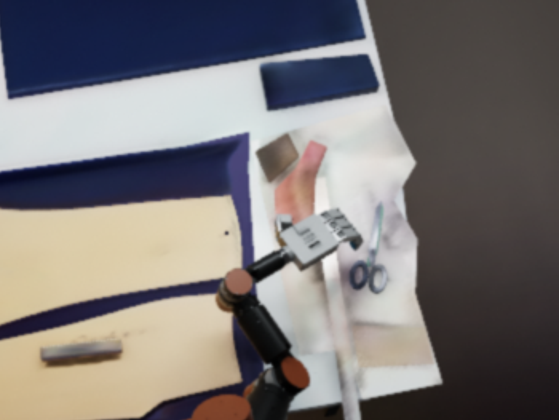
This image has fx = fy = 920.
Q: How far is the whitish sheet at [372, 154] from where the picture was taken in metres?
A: Approximately 2.57 meters
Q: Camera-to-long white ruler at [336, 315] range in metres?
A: Approximately 2.37 meters
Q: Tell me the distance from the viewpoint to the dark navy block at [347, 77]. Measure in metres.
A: Approximately 2.63 meters
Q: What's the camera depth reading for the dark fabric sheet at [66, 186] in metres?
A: Approximately 2.48 meters
